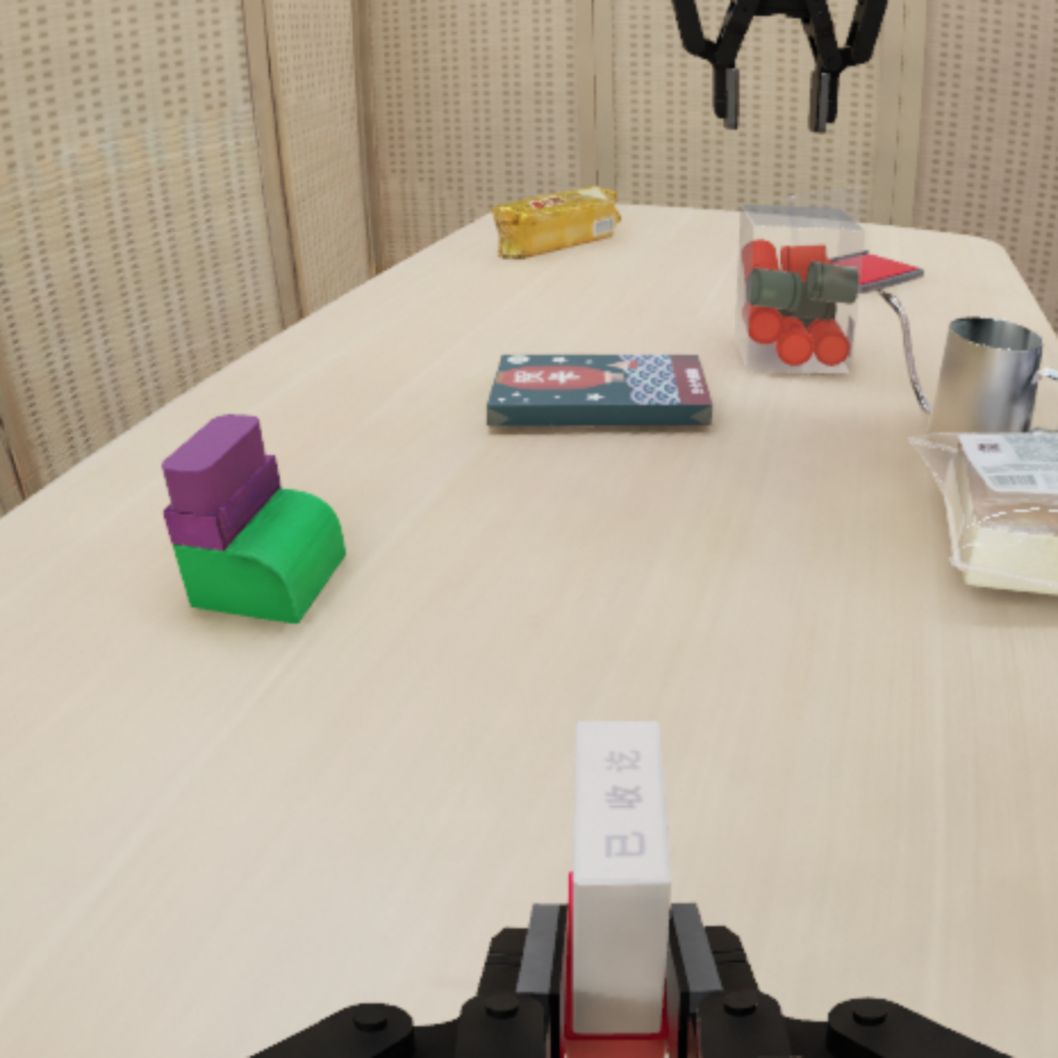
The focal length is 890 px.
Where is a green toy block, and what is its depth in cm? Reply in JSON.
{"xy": [299, 533], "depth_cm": 41.5}
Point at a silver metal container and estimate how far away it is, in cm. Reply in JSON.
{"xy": [972, 383], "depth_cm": 51.6}
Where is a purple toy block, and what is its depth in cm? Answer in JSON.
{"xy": [196, 478], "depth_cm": 37.5}
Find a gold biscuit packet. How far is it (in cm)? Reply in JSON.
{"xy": [558, 221], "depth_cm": 98.3}
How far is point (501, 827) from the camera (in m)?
0.300
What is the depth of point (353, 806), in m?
0.306
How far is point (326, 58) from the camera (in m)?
1.414
